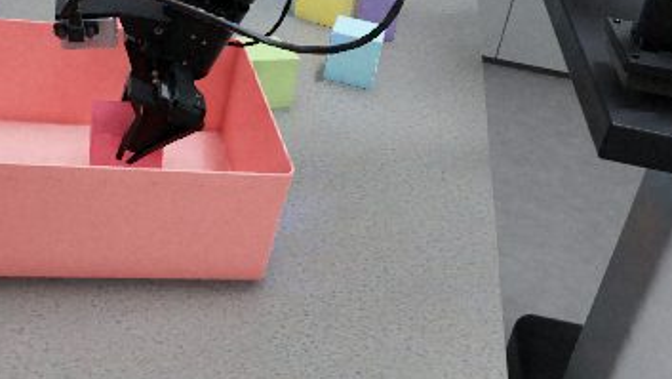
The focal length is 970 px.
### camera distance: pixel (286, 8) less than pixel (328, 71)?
Yes.

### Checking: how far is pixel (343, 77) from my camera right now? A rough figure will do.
108 centimeters.

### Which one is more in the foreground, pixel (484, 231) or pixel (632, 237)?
Pixel (484, 231).

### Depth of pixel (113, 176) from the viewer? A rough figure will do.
64 centimeters.

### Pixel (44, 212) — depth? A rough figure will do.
65 centimeters.

